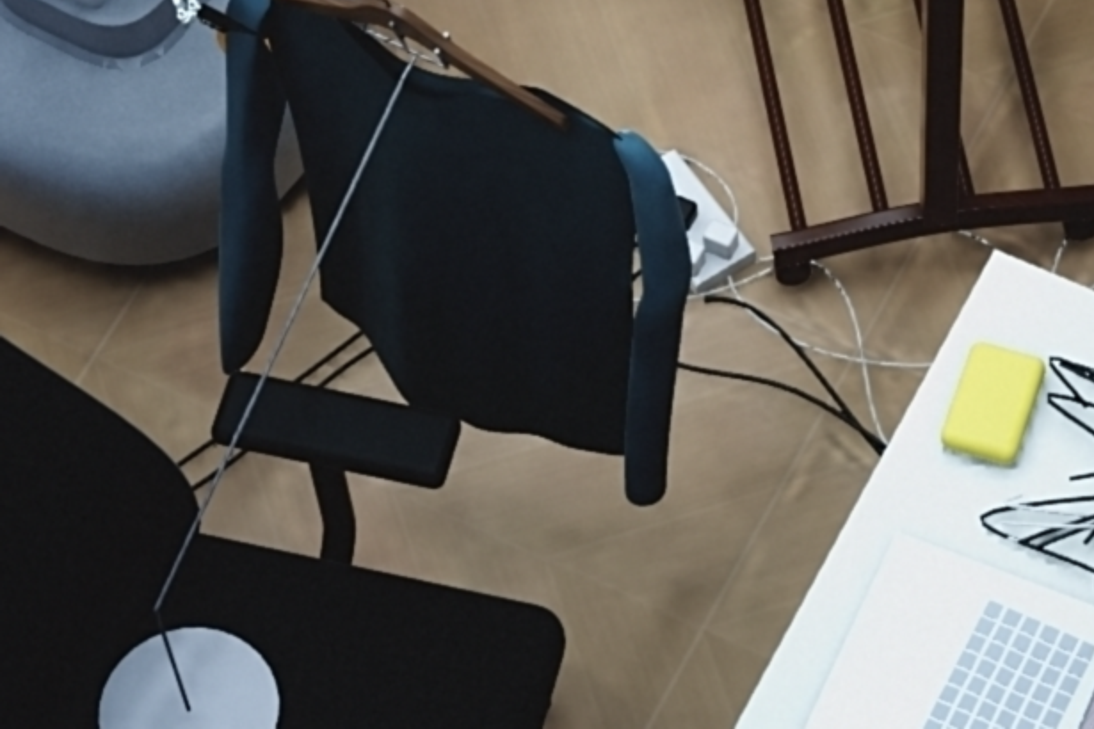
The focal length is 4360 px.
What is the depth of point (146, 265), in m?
5.17
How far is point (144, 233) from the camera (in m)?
5.03
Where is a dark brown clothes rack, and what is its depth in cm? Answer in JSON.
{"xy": [952, 180], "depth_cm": 496.3}
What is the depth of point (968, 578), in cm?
406.6
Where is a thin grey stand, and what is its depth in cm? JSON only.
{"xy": [201, 671], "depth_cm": 436.5}
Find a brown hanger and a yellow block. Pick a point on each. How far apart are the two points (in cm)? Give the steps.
Brown hanger: at (365, 6), depth ≈ 399.8 cm
Yellow block: at (1007, 408), depth ≈ 414.1 cm
Difference in the image plane ≈ 70.6 cm
Depth difference = 414.1 - 399.8 = 14.3 cm
Total distance = sqrt(difference in the image plane^2 + depth difference^2) = sqrt(70.6^2 + 14.3^2) = 72.0 cm
